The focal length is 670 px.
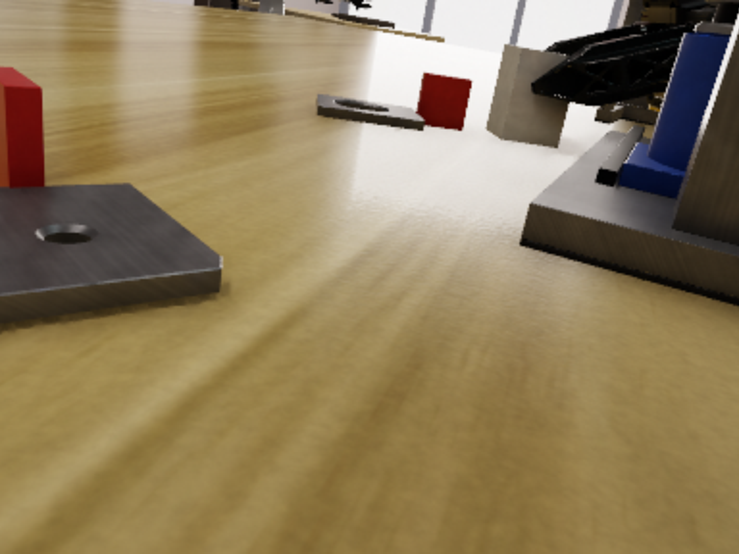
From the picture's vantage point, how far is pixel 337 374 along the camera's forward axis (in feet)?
0.34

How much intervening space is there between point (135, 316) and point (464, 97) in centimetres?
26.5

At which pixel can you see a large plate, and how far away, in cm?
(433, 106), 34.0 cm

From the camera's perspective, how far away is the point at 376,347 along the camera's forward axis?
0.11 meters

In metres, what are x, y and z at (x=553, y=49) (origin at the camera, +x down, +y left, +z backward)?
(-0.121, -0.098, -0.353)

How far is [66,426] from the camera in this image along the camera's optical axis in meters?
0.08

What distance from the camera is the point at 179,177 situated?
0.616ft

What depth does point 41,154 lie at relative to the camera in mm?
142

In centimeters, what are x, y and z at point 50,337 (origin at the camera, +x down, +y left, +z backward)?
(0.9, 4.7, -10.0)

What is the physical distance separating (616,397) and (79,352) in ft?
0.28

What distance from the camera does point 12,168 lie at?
139 mm

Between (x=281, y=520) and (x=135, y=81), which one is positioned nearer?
(x=281, y=520)

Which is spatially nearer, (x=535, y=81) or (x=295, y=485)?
(x=295, y=485)

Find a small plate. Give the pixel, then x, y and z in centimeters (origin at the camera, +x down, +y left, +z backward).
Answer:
[8, 224], at (-1.0, 6.6, -12.2)

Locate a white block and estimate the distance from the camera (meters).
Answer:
[518,74], 0.324 meters

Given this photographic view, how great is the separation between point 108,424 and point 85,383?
1.0 cm

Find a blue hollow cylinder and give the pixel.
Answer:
(726, 220)

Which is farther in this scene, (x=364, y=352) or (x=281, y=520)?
(x=364, y=352)

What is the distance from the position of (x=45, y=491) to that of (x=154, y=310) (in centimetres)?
4.5

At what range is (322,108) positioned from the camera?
0.32m

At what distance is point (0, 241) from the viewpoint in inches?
4.51
